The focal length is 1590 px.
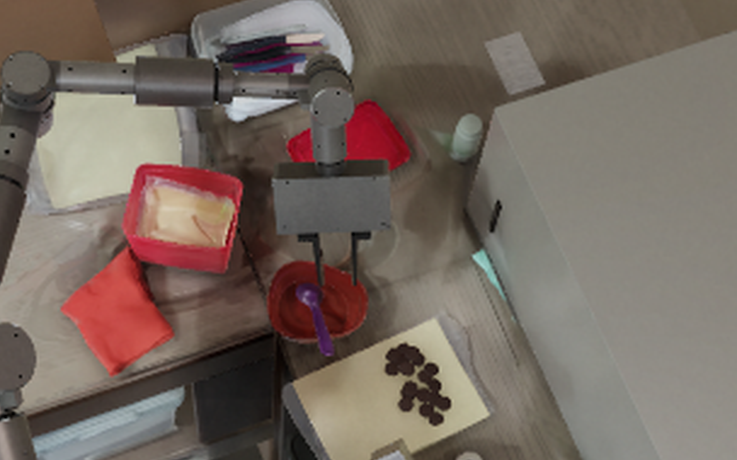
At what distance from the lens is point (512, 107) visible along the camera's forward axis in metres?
2.111

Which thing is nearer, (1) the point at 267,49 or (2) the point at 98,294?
(2) the point at 98,294

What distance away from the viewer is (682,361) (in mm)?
1976

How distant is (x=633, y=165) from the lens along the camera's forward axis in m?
2.086

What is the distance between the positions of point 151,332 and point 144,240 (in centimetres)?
13.4

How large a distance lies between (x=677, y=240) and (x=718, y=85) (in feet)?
0.792

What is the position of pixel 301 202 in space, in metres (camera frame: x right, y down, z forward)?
(-0.085, -0.036, 2.040)

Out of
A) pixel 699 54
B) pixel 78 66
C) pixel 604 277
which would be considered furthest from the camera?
pixel 699 54

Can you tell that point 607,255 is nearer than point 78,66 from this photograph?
No

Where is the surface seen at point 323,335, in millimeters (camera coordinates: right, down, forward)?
(-62, 146, 2207)

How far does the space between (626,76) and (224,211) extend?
60.2 centimetres

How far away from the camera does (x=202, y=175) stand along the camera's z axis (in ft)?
7.453

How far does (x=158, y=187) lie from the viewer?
89.90 inches

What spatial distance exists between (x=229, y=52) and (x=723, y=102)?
2.491ft

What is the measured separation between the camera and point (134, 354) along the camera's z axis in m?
2.251

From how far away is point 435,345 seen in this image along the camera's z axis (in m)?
2.294

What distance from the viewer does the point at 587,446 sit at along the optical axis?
218.4 cm
